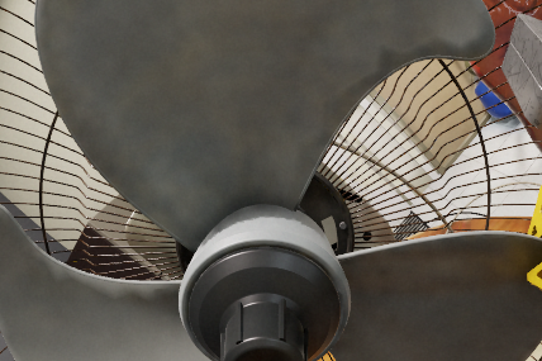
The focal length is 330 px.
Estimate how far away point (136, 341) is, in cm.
16.7
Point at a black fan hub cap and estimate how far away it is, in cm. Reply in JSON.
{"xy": [271, 316], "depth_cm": 10.0}
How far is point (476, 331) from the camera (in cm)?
15.8
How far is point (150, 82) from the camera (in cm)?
11.9
